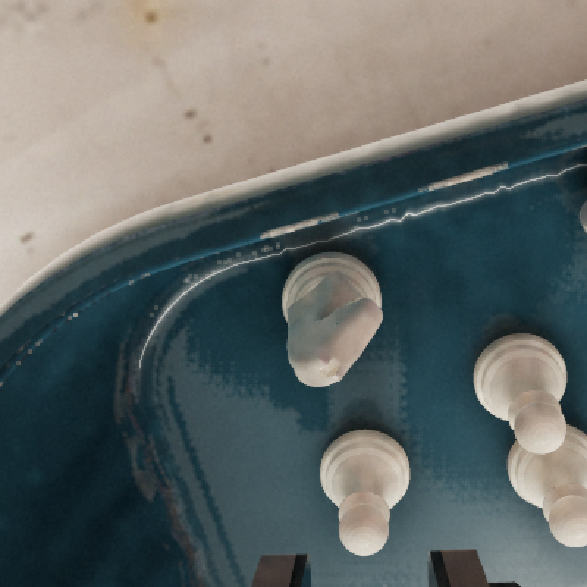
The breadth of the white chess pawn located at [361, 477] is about 0.6 inches.
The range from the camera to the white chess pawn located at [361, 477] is 7.2 inches.
